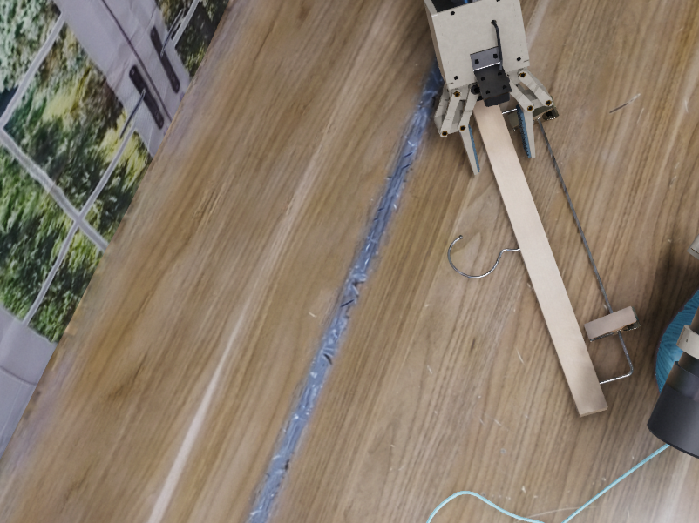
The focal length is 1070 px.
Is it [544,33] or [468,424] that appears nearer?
[468,424]

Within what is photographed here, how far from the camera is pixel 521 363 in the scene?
104.5 centimetres

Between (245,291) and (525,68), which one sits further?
(245,291)

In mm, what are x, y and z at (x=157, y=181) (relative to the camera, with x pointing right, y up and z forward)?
(-213, 89, 1175)

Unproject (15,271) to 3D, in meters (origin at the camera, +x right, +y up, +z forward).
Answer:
(-0.313, -0.009, 0.991)

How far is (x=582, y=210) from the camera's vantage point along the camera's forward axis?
3.581 ft

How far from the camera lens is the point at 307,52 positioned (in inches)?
47.45

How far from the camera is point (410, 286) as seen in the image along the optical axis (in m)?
1.09

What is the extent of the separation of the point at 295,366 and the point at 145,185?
0.27 meters

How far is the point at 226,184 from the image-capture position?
45.73 inches

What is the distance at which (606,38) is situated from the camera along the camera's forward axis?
115.6 cm

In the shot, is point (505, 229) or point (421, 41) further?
point (421, 41)

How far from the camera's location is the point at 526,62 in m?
1.01

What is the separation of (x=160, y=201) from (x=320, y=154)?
18.3cm

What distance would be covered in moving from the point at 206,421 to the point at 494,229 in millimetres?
352

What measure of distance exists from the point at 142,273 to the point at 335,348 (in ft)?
0.75

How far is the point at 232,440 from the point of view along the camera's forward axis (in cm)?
106.0
